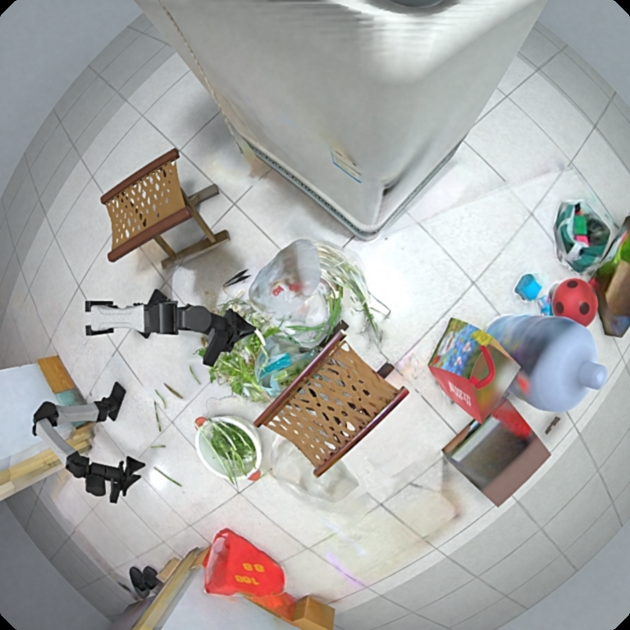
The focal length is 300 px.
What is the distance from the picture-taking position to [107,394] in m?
1.134

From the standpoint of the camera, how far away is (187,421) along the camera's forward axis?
1079 mm

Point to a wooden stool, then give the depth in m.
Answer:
(150,228), 0.726 m

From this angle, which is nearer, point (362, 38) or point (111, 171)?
point (362, 38)

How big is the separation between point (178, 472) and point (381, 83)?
56.15 inches

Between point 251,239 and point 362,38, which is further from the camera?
point 251,239

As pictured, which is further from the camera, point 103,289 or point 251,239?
point 103,289

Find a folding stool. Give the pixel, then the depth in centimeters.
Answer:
(365, 385), 68.7 centimeters

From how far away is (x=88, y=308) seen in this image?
2.004ft

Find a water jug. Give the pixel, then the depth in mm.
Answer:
[560, 354], 532 mm

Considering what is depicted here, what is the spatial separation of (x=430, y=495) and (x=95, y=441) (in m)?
1.603

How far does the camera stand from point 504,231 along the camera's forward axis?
2.994ft

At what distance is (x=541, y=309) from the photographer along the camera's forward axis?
881 mm

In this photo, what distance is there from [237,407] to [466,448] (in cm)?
83.5

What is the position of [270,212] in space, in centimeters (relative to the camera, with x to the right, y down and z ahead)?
(-15.9, -36.3, 101.5)

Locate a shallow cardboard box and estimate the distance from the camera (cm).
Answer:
[481,455], 85.8 cm

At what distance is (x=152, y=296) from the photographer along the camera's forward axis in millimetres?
1066

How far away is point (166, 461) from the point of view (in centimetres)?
110.2

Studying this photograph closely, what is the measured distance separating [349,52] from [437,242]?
856 millimetres

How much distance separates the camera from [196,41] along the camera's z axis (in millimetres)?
322

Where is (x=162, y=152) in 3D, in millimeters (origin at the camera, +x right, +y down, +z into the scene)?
(-678, -721, 1070)
